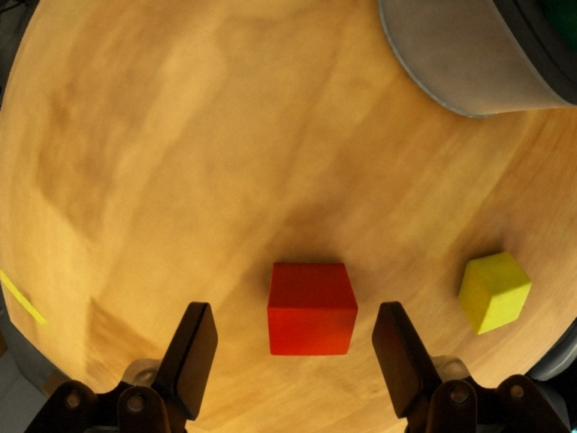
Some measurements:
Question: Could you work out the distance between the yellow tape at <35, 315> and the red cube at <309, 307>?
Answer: 289 mm

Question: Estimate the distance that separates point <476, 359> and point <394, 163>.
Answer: 193 mm

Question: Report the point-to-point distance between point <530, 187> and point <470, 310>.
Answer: 80 mm

